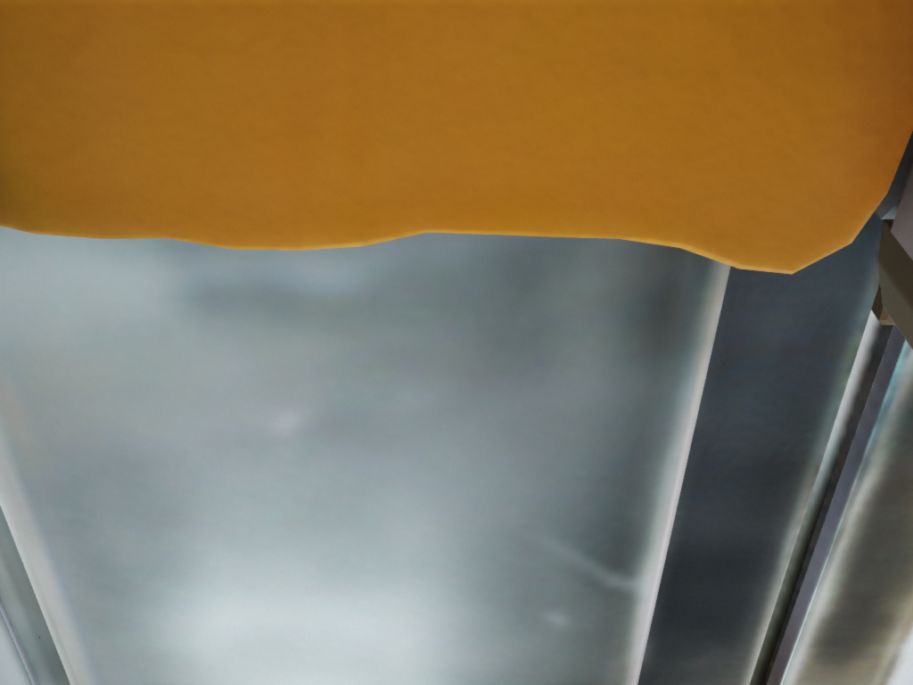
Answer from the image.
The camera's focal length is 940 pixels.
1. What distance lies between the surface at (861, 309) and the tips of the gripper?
138 mm
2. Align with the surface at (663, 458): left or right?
right
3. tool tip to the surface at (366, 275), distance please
61 mm
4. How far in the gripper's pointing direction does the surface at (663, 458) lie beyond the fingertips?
44 mm
